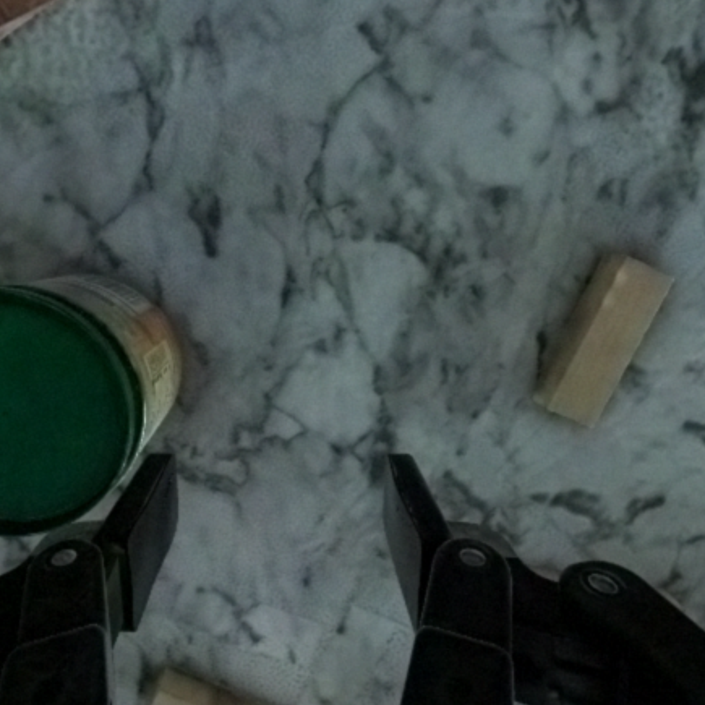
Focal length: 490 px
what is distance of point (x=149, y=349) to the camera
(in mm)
Somewhere near 180 mm.

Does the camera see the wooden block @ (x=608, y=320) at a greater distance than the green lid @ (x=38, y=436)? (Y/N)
Y

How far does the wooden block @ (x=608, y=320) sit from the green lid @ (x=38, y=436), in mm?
233 mm

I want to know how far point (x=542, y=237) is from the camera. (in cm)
Its depth is about 23.2 cm.

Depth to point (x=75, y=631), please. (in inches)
Roughly 2.4 in.

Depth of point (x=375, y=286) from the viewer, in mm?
Around 227 mm.

